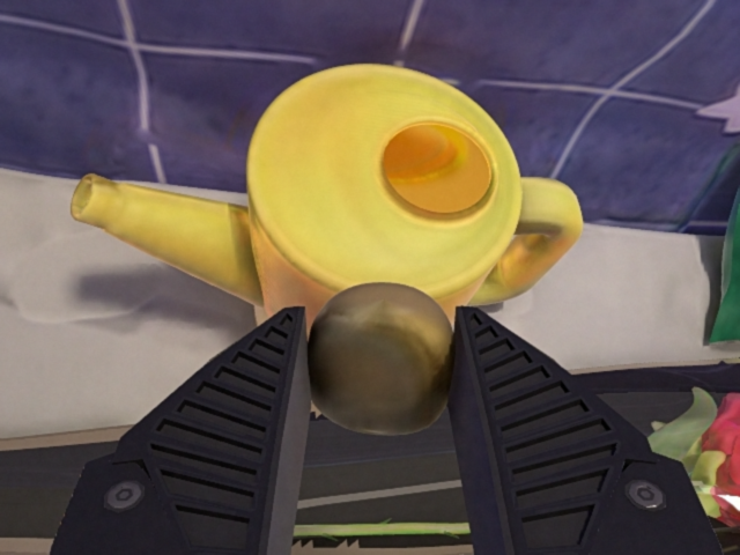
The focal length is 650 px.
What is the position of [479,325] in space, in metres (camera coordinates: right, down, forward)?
(0.021, 0.009, 0.128)

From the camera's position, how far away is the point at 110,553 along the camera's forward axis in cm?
8.6

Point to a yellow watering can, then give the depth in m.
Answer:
(326, 171), 0.221 m

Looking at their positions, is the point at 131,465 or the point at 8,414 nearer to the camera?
the point at 131,465

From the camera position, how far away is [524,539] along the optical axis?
0.287ft

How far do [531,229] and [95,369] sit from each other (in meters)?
0.201

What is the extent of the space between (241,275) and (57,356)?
10.8 centimetres

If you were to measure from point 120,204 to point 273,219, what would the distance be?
55mm

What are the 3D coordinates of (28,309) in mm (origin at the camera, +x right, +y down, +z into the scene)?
(-158, 15, 303)

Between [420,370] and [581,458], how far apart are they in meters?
0.037

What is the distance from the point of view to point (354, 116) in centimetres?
23.3

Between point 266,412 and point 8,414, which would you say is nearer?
point 266,412

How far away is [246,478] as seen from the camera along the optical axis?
98mm

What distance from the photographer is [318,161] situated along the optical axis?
223mm

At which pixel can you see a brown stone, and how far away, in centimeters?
(372, 383), 13.0 centimeters

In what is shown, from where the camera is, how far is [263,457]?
9.9 centimetres

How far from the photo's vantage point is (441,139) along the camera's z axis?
27.1cm

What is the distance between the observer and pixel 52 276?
311 millimetres

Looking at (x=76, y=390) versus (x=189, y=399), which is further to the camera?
(x=76, y=390)
